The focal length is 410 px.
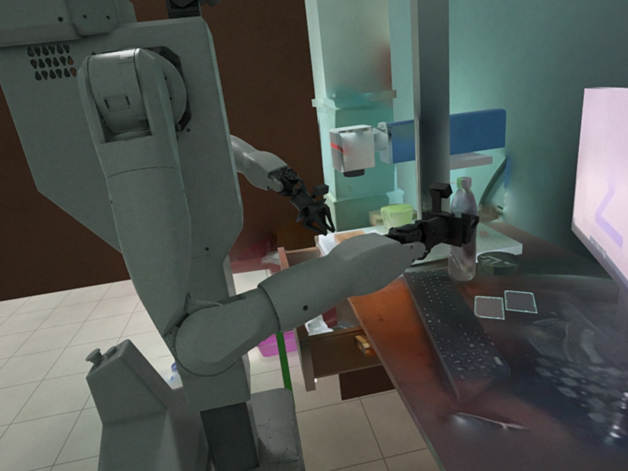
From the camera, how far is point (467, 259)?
962 millimetres

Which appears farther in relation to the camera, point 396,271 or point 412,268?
point 412,268

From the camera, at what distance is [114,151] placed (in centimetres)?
60.3

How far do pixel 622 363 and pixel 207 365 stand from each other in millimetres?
676

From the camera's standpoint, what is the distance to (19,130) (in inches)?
30.11

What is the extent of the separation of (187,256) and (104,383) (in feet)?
1.910

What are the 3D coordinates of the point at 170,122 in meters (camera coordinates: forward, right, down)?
(0.668, -0.237, -0.185)

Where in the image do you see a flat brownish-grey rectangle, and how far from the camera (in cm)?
[485,311], 87.1 cm

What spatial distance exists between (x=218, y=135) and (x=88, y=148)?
9.93 inches

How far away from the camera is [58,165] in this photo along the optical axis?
0.793 meters

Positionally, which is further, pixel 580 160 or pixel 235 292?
pixel 235 292

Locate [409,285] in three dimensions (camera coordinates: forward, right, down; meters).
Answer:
(0.988, 0.234, 0.122)

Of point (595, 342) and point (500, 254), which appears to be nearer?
point (595, 342)

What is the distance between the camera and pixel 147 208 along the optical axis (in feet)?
1.998

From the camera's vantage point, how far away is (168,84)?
0.730 m

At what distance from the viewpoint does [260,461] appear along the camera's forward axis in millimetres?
1158

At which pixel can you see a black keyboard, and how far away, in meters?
(451, 336), 0.772 meters

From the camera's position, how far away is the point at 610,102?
2.260ft

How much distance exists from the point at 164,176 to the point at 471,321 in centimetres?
63.5

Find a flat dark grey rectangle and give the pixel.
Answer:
[514, 303]

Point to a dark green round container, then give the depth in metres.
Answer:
[505, 265], 1.010 metres
